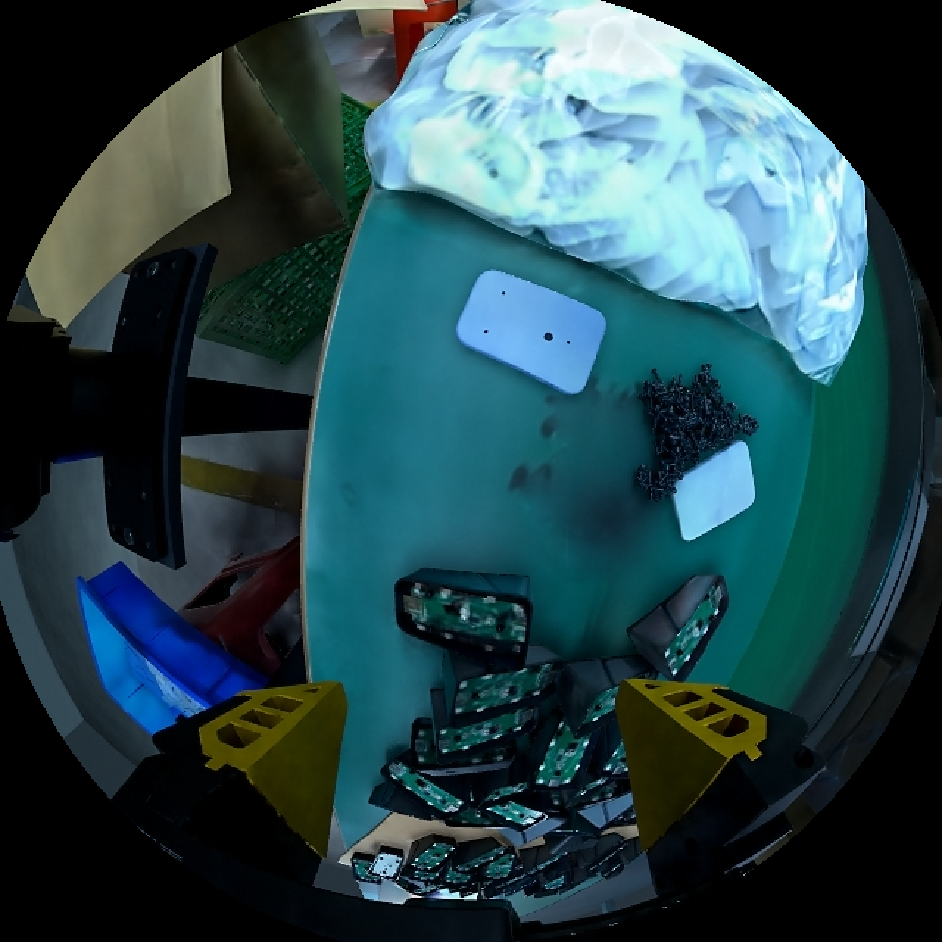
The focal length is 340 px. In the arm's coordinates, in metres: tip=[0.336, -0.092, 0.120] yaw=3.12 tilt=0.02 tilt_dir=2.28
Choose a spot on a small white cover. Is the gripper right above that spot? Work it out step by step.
Small white cover: at (696, 496)
Where the gripper would land: (477, 627)
Error right in the picture ≈ 0.129 m
Error up in the picture ≈ 0.056 m
Picture right, in the arm's axes = (cos(yaw), sin(yaw)) = (cos(3.12), sin(3.12)) = (-1.000, 0.022)
Picture up, in the arm's axes = (-sin(yaw), cos(yaw)) = (-0.022, -1.000)
Move = error right × picture right + error up × picture up = 0.129 × (-1.000, 0.022) + 0.056 × (-0.022, -1.000) = (-0.130, -0.053) m
Goal = tip + move = (0.336, -0.092) + (-0.130, -0.053) = (0.206, -0.145) m
Length of the move = √((-0.130)² + (-0.053)²) = 0.140 m
Lined up (within 0.02 m)? 0.140 ≥ 0.02, so no
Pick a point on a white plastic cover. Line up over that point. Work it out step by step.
White plastic cover: at (505, 321)
Where the gripper would land: (477, 627)
Error right in the picture ≈ 0.014 m
Error up in the picture ≈ 0.144 m
Picture right, in the arm's axes = (cos(yaw), sin(yaw)) = (cos(3.12), sin(3.12)) = (-1.000, 0.022)
Picture up, in the arm's axes = (-sin(yaw), cos(yaw)) = (-0.022, -1.000)
Move = error right × picture right + error up × picture up = 0.014 × (-1.000, 0.022) + 0.144 × (-0.022, -1.000) = (-0.017, -0.144) m
Goal = tip + move = (0.336, -0.092) + (-0.017, -0.144) = (0.319, -0.236) m
Length of the move = √((-0.017)² + (-0.144)²) = 0.145 m
Lined up to begin with (within 0.02 m)? 0.145 ≥ 0.02, so no
